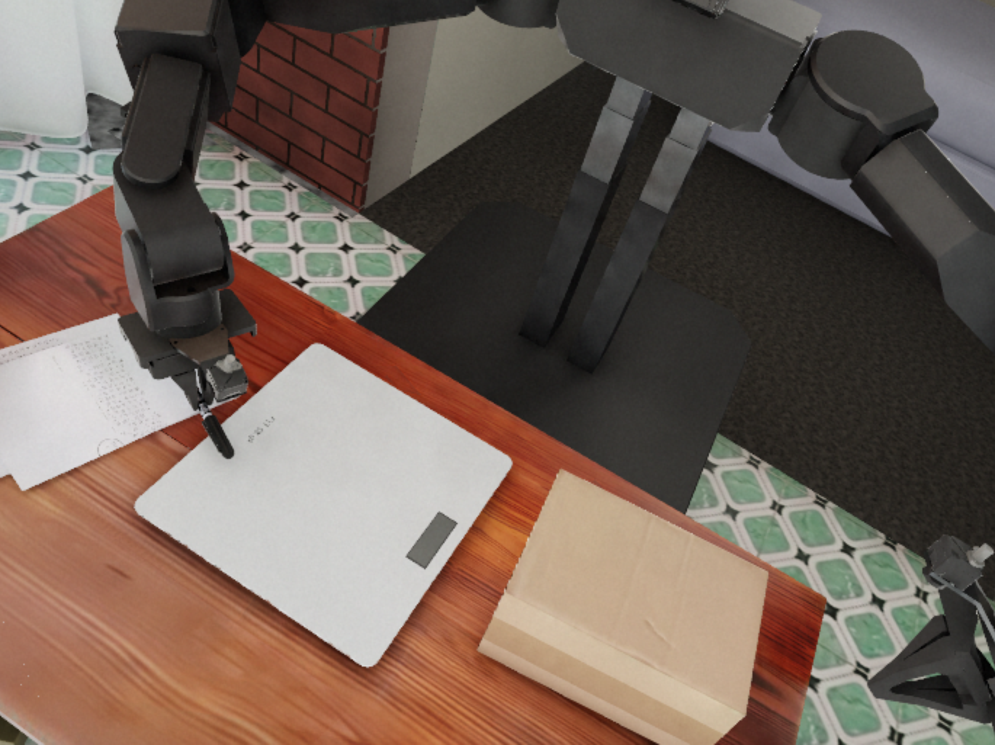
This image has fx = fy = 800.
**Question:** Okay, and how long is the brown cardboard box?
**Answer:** 21.1cm or so.

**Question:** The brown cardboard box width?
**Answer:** I'd say 14.6cm.

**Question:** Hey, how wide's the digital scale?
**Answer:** Best guess: 26.2cm.

